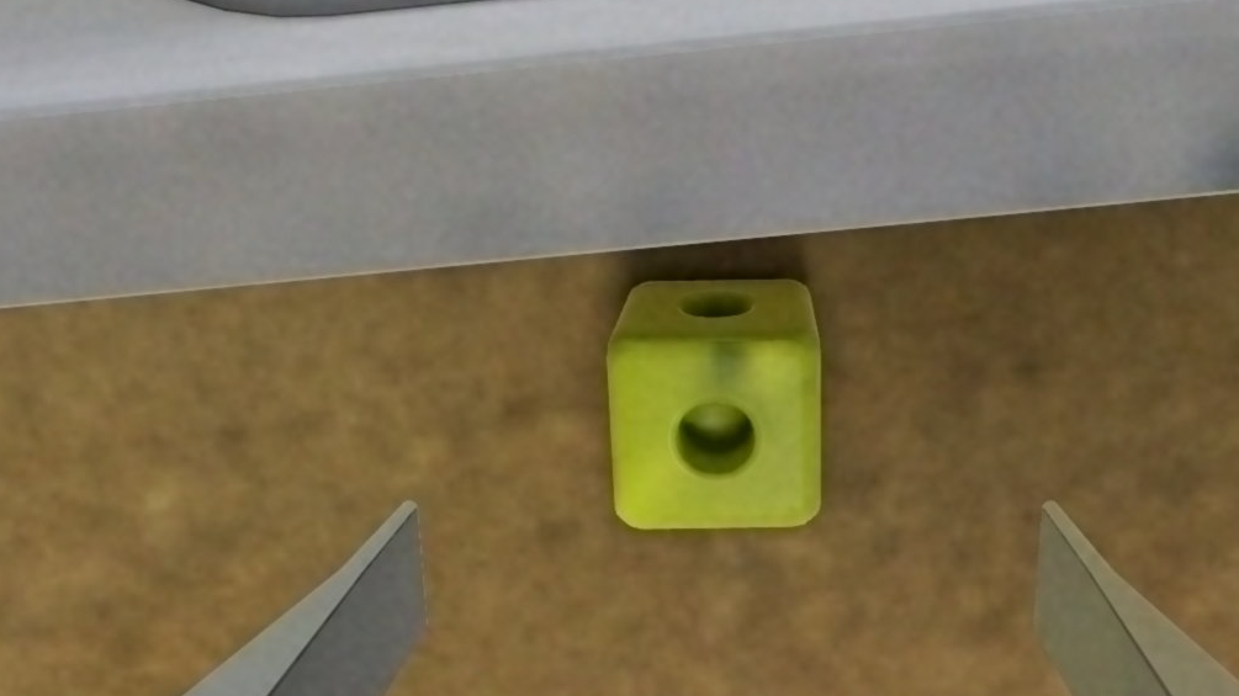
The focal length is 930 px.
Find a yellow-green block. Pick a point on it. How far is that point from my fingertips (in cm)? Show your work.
Where the fingertips would meet: at (730, 559), depth ≈ 12.2 cm
Yellow-green block: at (691, 394), depth ≈ 14.4 cm
Forward = object depth − fingertip depth = 14.4 − 12.2 = 2.2 cm
Right of the fingertips ≈ -0.7 cm
Down from the fingertips ≈ -1.8 cm
Distance = √(forward² + right² + down²) = √(2.2² + (-0.7)² + (-1.8)²) = 2.9 cm
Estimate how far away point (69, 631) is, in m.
0.190
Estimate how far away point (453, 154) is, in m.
0.066
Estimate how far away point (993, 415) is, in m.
0.180
